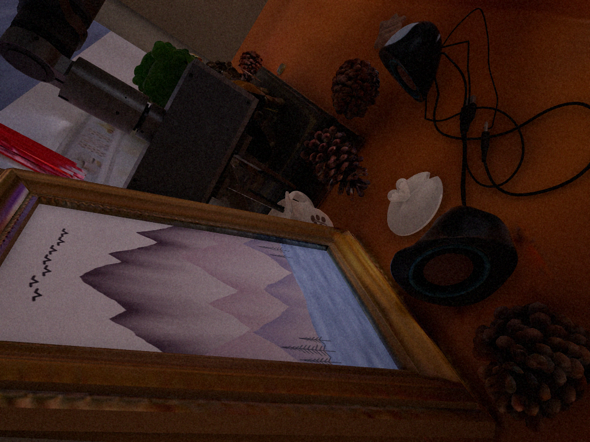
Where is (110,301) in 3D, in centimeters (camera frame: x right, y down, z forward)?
(-12.8, 5.6, 32.0)

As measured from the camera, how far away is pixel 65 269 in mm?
338

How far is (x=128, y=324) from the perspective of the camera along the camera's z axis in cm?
30.4

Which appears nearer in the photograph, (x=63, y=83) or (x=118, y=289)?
(x=118, y=289)

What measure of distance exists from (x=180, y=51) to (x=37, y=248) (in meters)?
0.559

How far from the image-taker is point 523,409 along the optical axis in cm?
23.5

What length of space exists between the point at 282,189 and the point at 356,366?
36.8 cm

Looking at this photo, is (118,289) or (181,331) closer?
(181,331)

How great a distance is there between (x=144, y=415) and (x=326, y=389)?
0.351 feet

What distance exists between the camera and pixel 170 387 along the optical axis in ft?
0.818

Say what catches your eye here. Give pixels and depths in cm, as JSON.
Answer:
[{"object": "glossy black electronics", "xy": [408, 59], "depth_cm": 52.6}, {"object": "brown pine cone", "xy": [546, 354], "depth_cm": 24.6}, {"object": "black speaker", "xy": [443, 266], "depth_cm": 35.0}]

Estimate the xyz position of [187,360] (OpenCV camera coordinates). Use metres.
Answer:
(-0.065, 0.085, 0.280)

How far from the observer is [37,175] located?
16.79 inches

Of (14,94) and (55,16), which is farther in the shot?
(14,94)

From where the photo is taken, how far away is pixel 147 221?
444mm

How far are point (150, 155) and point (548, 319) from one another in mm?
393

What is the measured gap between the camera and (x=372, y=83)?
629 millimetres

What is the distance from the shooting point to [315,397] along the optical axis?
0.279 m
